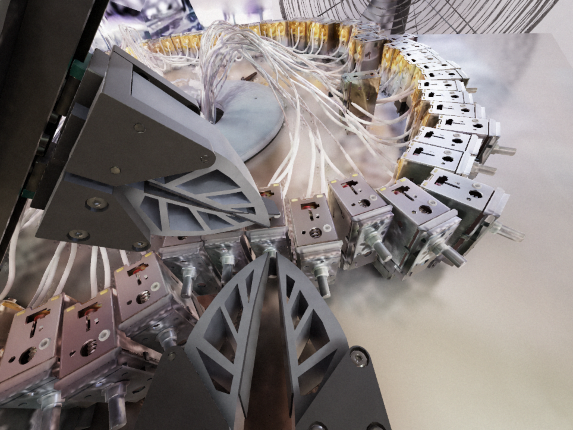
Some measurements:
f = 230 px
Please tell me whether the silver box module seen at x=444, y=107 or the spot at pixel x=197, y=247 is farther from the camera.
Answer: the silver box module seen at x=444, y=107
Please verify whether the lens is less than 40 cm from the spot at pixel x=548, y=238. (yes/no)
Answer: yes
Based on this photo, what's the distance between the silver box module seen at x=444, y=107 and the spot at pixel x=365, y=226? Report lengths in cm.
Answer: 14.6 cm
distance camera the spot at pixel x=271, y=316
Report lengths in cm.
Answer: 16.5 cm
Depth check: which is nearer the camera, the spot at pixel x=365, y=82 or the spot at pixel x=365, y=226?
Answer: the spot at pixel x=365, y=226
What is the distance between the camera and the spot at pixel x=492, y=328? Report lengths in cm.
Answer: 14.9 cm
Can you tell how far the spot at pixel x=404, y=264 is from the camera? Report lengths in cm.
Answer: 14.6 cm
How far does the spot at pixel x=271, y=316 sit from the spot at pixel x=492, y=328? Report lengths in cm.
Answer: 13.9 cm
